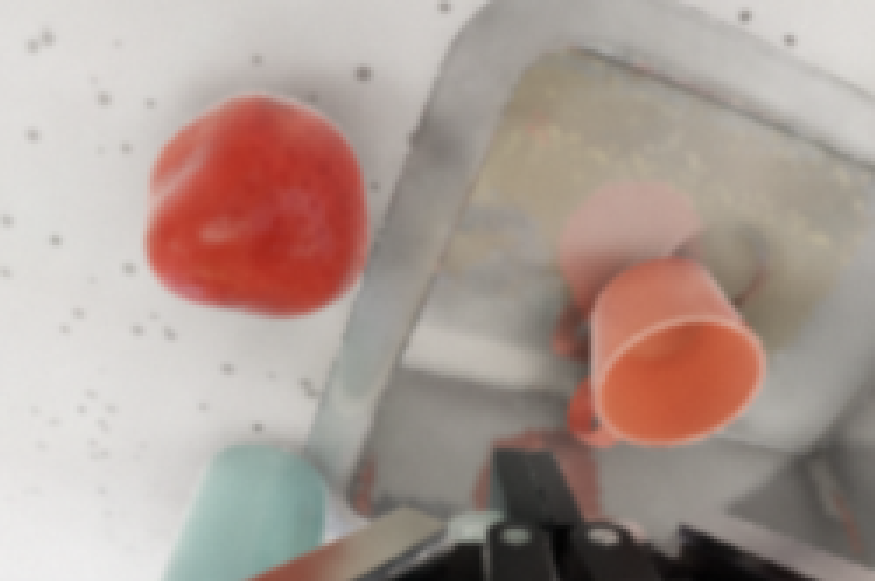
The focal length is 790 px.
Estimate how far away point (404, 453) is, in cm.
26.2
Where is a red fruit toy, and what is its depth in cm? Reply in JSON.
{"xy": [211, 232], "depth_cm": 12.8}
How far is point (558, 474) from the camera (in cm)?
15.2
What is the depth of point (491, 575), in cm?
11.2
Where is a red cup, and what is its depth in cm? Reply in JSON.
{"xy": [708, 365], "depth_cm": 26.4}
